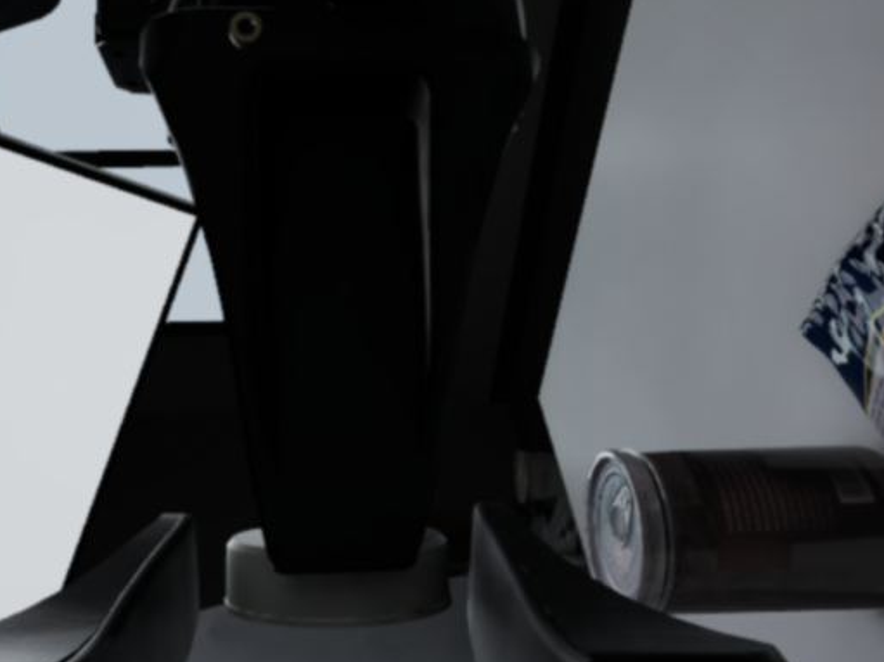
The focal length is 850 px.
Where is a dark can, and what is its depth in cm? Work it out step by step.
Pixel: (813, 521)
Edge pixels: (779, 448), (785, 611)
Apparent size = √((785 − 779)² + (611 − 448)²) = 163 px
Actual size ≈ 6.9 cm
Distance from the camera = focal length × actual size / apparent size = 850 × 6.9 / 163 = 36.0 cm
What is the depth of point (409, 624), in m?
0.92
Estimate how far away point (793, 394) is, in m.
0.44
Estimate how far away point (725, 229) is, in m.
0.51
